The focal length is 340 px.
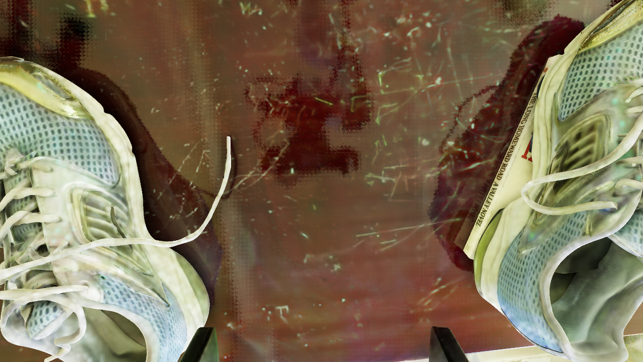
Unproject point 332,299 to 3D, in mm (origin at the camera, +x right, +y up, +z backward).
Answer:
(11, -116, -331)

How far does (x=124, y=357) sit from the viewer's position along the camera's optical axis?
278mm

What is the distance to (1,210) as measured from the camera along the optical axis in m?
0.22

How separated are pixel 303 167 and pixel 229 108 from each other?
79 mm

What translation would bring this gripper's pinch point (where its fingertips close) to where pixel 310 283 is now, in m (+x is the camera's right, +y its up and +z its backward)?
(-0.012, -0.030, -0.172)

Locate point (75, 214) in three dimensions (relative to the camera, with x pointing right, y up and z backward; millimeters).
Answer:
(-160, -22, -220)

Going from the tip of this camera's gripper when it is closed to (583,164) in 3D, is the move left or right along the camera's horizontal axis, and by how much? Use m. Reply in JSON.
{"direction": "right", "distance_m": 0.166}

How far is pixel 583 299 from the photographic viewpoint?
264mm

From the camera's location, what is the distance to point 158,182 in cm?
29.6

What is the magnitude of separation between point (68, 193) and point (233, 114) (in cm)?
12.9

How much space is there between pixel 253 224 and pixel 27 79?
0.625 ft

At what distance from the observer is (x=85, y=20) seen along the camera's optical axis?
0.861 ft

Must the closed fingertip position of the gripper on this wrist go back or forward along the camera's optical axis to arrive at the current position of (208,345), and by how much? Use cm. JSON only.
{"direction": "back", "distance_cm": 2.8}

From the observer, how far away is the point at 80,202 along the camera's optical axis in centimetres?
22.4

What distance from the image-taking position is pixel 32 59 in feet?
0.88

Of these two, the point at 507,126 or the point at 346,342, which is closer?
the point at 507,126

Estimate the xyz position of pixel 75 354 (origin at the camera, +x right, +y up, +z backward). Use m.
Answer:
(-0.177, -0.125, -0.243)

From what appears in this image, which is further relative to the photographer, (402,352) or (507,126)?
(402,352)

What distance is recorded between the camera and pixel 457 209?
312 millimetres

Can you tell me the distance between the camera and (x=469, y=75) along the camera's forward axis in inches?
11.16

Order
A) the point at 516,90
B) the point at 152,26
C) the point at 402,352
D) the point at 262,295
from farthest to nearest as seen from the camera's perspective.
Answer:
the point at 402,352 > the point at 262,295 > the point at 516,90 > the point at 152,26

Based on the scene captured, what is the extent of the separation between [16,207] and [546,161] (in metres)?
0.38

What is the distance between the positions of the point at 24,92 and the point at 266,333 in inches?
10.93

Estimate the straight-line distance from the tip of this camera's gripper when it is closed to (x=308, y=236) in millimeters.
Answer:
161

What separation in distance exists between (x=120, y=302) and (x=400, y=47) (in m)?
0.28

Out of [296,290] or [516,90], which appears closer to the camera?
[516,90]

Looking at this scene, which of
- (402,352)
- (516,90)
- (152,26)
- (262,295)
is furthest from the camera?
(402,352)
